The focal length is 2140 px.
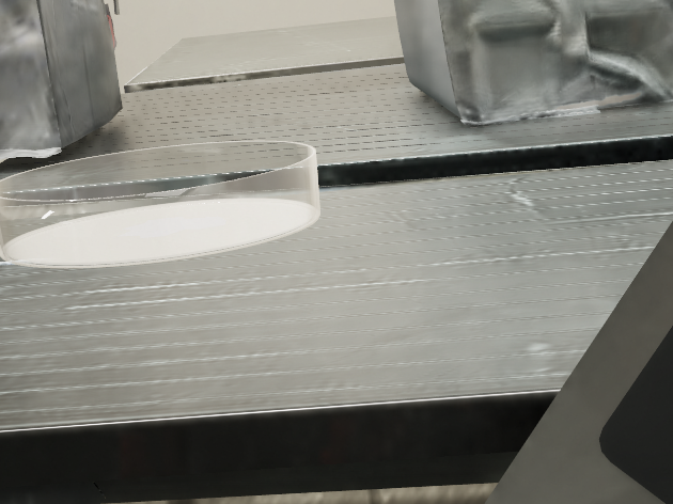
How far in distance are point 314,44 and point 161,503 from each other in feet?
2.46

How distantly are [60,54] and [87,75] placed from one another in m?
0.03

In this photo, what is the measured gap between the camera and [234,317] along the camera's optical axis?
0.48 metres

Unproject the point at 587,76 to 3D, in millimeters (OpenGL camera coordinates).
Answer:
(89, 62, -760)

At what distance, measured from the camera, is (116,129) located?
2.825ft

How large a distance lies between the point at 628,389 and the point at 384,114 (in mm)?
605

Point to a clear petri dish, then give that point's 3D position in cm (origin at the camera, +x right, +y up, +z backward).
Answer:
(281,185), at (-1.4, 1.8, -56.4)

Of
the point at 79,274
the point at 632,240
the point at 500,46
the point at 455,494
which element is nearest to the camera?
the point at 455,494

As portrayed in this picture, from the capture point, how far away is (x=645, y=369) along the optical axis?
212 mm

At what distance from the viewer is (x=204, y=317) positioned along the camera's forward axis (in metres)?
0.48

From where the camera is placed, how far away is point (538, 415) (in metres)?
0.39

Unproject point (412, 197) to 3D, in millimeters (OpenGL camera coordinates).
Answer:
(22, 16, -612)

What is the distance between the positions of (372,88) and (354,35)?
0.26 metres

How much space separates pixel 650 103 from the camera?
2.502ft

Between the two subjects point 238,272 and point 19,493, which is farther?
point 238,272

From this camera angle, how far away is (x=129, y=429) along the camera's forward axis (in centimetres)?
39.8

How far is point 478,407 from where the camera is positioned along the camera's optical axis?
38.8cm

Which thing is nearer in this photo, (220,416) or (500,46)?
(220,416)
